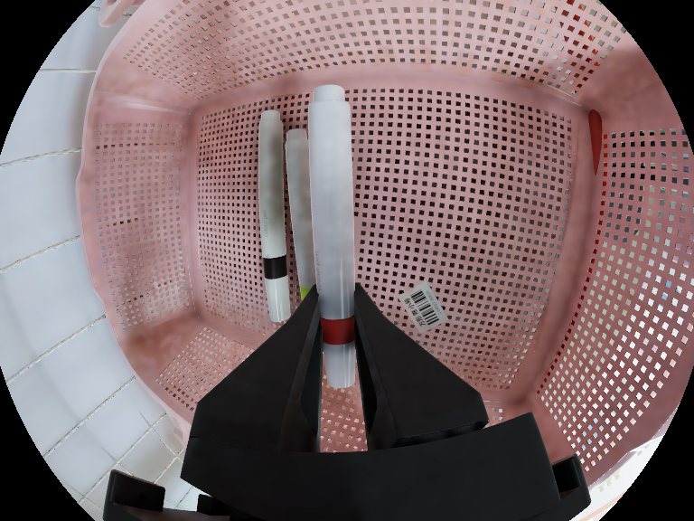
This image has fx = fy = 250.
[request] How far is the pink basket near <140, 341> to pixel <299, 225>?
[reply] about 178 mm
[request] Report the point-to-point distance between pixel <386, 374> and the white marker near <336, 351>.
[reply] about 57 mm
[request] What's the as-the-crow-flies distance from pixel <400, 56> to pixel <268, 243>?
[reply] about 124 mm
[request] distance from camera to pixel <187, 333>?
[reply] about 187 mm
